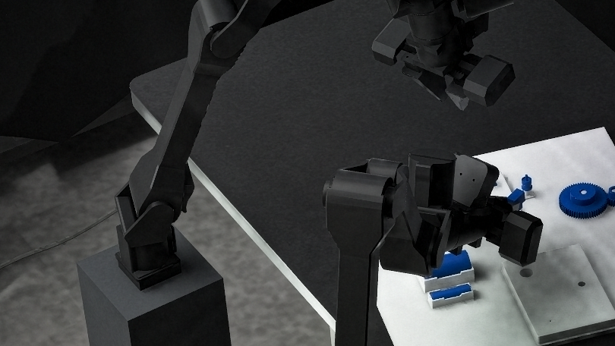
Where along the depth axis is the spot at pixel column 585, row 294, counting from the camera? Use a full sentence. Answer: The z-distance from the camera to the spot at pixel column 585, row 294 is 385 centimetres.
What's the distance from my viewpoint to the spot at pixel column 455, row 284? Use a full sentence. Answer: The depth of the spot at pixel column 455, row 284 is 390 centimetres.
distance camera the spot at pixel column 343, row 341
Use a full sentence. Answer: Relative to the camera, the spot at pixel column 343, row 341 sits at a depth of 353 centimetres.
How far is the spot at pixel column 234, row 242 from me, looking through this camera? Use a full sentence. Answer: Seen from the camera, the spot at pixel column 234, row 242 lies at a depth of 533 centimetres.
How far into the scene is the spot at pixel column 322, row 127, counting from the camera? Use a full sentence. Answer: Seen from the camera, the spot at pixel column 322, row 127 lies at a depth of 419 centimetres.
The spot at pixel column 498, row 295 is how far from the camera? Use a full sentence. Answer: The range from the camera to the spot at pixel column 498, row 295 is 388 centimetres.
